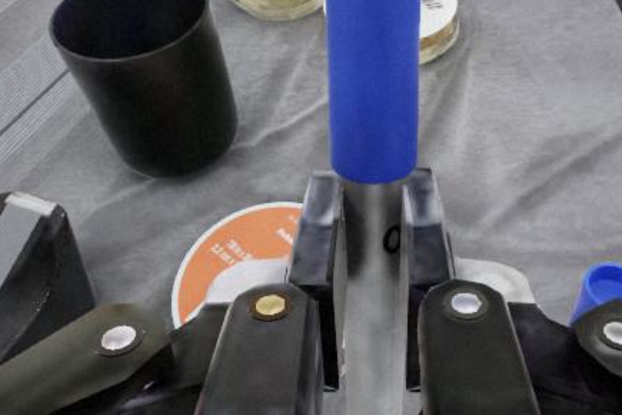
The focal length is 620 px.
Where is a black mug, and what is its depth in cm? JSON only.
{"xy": [156, 66], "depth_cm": 31.1}
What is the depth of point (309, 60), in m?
0.459
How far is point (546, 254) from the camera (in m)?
0.343
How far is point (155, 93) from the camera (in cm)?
32.2
